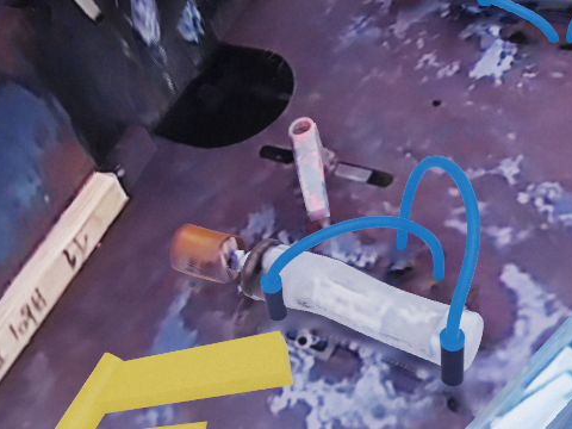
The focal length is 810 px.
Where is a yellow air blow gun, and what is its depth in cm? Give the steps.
Pixel: (259, 359)
Edges: (76, 396), (287, 349)
Size in the image = √((287 − 76)² + (396 − 349)²) = 216 px
Actual size ≈ 12.2 cm
Distance = focal length × actual size / size in the image = 810 × 12.2 / 216 = 45.8 cm
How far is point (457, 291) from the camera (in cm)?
36.1
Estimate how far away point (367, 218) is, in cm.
41.1
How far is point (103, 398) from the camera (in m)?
0.447
